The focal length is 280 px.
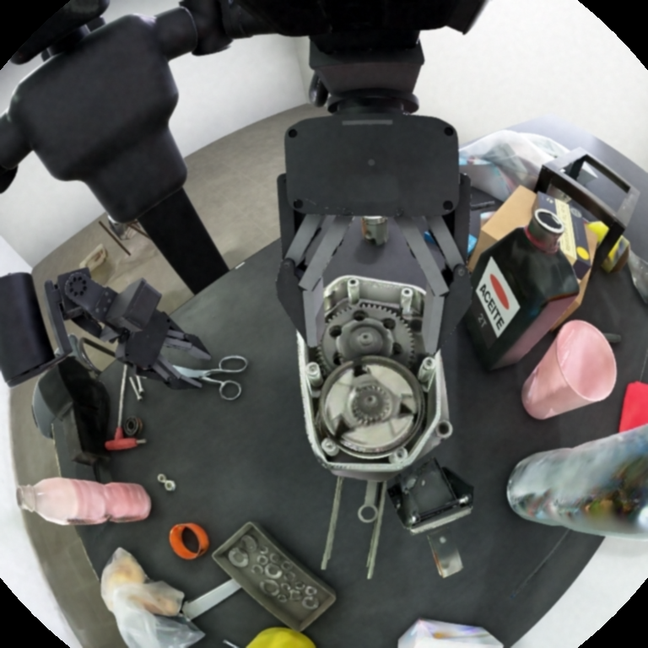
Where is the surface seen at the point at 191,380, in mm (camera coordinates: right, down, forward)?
(-192, 81, 374)

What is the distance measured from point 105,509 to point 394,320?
420mm

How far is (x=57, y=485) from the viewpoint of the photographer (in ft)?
0.59

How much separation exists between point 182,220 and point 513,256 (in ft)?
2.46

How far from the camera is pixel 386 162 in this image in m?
0.11

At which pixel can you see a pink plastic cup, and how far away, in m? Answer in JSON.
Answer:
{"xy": [580, 348], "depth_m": 0.253}

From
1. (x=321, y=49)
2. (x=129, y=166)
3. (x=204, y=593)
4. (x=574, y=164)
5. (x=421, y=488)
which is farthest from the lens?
(x=574, y=164)

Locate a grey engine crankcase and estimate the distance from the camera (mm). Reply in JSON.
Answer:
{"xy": [380, 407], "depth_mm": 207}

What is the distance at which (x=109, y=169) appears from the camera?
32.6cm

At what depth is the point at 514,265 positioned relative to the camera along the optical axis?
0.24 metres

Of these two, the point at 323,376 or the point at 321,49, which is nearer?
the point at 321,49

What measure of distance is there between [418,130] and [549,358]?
0.28 meters

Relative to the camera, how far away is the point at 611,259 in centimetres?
35.1

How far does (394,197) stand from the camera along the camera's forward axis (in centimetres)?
11.3

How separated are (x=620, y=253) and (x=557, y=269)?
40.1 centimetres

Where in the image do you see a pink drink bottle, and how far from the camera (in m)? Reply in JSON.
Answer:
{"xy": [74, 495], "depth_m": 0.192}

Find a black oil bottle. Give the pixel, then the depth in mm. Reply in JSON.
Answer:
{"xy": [537, 293], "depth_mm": 209}

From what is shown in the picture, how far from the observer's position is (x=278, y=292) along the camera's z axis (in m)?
0.16

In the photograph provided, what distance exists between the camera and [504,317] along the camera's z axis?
275 millimetres

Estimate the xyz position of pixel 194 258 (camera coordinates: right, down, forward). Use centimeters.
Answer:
(-38.9, -19.6, 77.5)

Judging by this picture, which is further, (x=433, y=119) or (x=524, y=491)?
(x=524, y=491)
